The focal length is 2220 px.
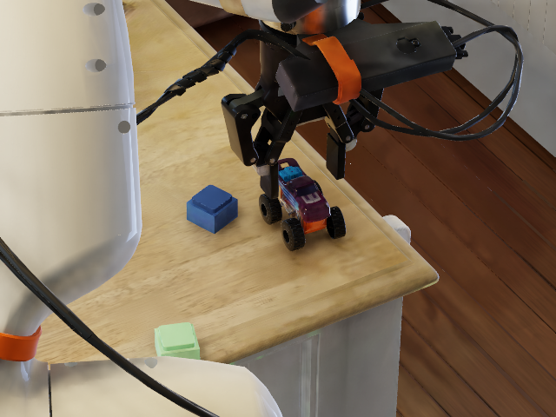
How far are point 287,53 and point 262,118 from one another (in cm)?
9.5

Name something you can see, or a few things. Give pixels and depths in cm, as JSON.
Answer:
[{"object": "toy monster truck", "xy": [310, 208], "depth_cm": 187.4}, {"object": "blue building block", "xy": [223, 208], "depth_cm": 190.9}]

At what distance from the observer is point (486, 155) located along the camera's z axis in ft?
11.579

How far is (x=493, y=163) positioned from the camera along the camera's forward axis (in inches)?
138.32

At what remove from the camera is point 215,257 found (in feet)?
6.191

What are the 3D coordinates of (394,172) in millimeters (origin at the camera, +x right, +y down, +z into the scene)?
(183, -57, 3491)

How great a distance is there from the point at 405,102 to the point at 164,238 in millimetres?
1774

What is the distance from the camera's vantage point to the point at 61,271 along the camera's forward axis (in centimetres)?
116.2

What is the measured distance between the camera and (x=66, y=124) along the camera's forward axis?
115.8cm

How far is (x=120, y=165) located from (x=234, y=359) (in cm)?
64.5

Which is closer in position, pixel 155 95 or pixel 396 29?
pixel 396 29

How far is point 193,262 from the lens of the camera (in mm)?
1881

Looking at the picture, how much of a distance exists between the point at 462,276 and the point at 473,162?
0.283 m

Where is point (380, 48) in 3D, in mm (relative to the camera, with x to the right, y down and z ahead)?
(80, -125, 1733)

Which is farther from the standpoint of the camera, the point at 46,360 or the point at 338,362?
the point at 338,362

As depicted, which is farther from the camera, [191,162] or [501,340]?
[501,340]

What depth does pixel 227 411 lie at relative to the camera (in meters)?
1.188

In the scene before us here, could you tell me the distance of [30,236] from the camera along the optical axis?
115.7cm
